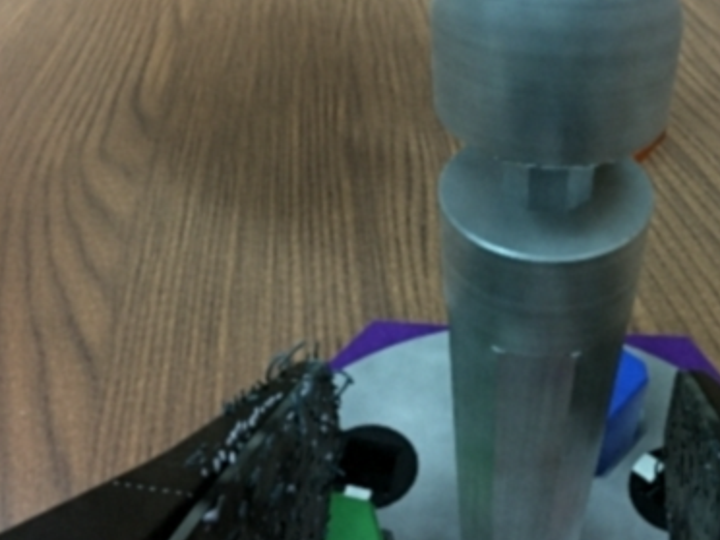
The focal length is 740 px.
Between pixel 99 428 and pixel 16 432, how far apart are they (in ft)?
0.090

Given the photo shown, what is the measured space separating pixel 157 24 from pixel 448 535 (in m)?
0.340

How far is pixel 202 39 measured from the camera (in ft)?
1.197

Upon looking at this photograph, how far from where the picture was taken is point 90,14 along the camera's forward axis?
413 mm

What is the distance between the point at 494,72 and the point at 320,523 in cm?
6.9

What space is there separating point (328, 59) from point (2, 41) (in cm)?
22.0

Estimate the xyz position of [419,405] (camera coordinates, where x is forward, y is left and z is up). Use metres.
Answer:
(0.153, -0.012, -0.028)

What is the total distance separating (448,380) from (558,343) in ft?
0.301

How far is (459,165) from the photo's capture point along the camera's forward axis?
69 mm

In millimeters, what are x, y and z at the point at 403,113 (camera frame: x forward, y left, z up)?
(293, -17, 63)

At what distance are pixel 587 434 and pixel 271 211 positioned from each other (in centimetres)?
18.8

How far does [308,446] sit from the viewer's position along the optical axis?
92 mm

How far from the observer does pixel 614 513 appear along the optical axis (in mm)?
128

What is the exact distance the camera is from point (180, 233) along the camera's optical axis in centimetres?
25.4

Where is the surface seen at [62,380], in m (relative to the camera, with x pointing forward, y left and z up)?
(0.211, 0.090, -0.033)

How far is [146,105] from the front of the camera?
1.056 feet

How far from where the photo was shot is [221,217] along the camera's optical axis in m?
0.257

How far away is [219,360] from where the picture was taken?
21.1 cm
